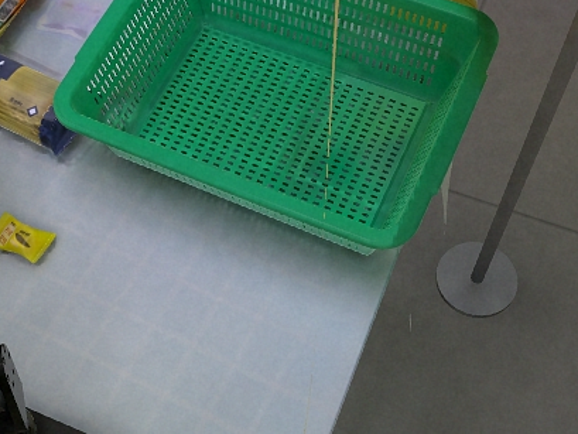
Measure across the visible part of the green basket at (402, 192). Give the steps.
Physical span ~ 35.2 cm
Edge pixels: (108, 7), (457, 146)
Span in the image = sqrt((457 - 108)**2 + (146 - 7)**2) = 376 px
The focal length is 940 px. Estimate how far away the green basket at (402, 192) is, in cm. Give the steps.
Depth = focal length * physical span / span in the image = 940 * 35.2 / 376 = 88.0 cm
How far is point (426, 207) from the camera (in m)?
0.775
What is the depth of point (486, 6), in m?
1.952
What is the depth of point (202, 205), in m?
0.908
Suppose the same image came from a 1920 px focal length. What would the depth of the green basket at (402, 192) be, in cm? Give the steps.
Depth = focal length * physical span / span in the image = 1920 * 35.2 / 376 = 179.7 cm
